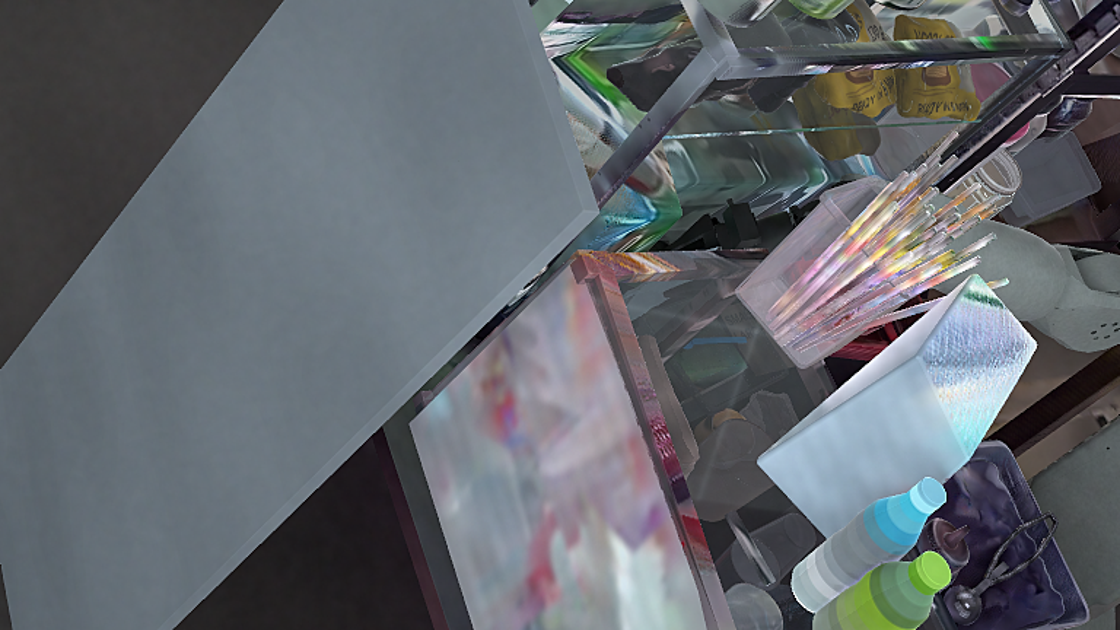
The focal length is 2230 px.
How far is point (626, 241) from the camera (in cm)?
240.6
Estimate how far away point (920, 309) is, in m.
2.077
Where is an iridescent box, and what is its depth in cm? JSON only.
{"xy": [901, 411], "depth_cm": 197.3}
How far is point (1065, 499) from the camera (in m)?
2.793
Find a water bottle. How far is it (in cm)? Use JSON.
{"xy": [878, 541], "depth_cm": 190.2}
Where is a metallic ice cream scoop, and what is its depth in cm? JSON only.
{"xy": [958, 607], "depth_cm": 252.7}
